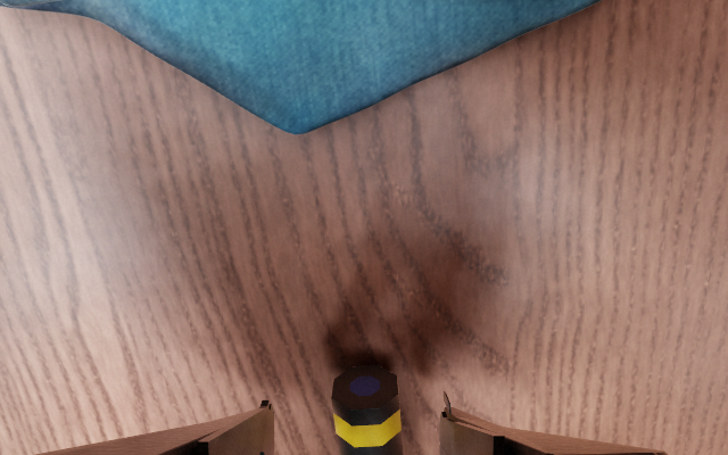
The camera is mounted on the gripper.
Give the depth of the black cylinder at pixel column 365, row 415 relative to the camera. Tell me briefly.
Looks like 15 centimeters.
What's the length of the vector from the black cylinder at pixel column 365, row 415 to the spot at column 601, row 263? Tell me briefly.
Somewhere around 8 centimeters.
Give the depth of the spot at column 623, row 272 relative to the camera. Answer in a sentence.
It's roughly 15 centimeters from the lens.
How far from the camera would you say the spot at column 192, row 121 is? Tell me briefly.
Approximately 14 centimeters.
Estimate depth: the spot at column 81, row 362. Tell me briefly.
About 17 centimeters from the camera.
